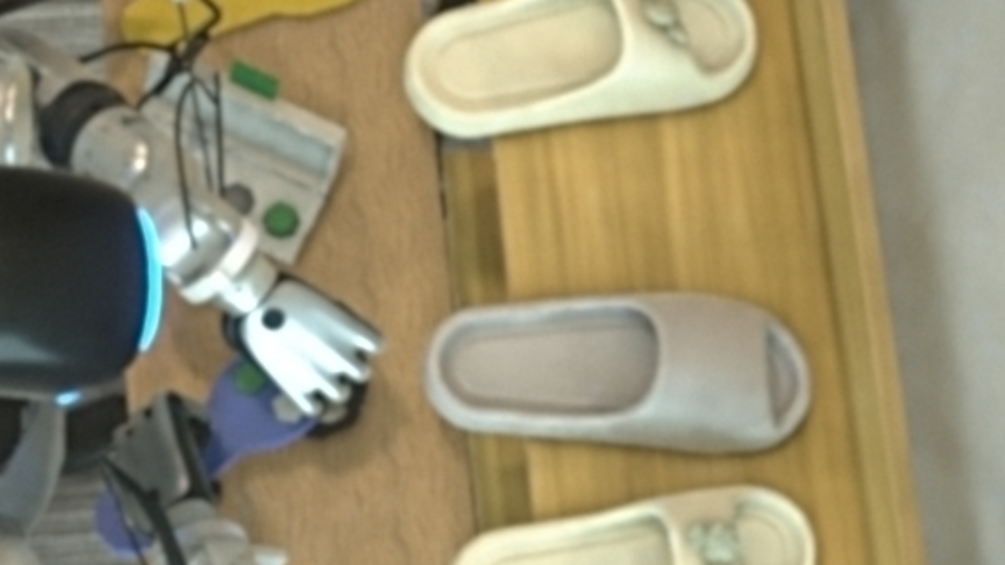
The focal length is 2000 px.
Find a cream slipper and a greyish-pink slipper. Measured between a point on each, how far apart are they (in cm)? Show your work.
Cream slipper: at (577, 23), depth ≈ 143.3 cm
Greyish-pink slipper: at (758, 371), depth ≈ 136.6 cm
Gap across the image ≈ 28.1 cm
Depth gap = 143.3 − 136.6 = 6.7 cm
Straight-line distance = √(gap across the image² + depth gap²) = √(28.1² + 6.7²) = 28.9 cm
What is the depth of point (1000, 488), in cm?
131.1
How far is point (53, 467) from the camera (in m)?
1.156
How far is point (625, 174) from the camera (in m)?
1.440
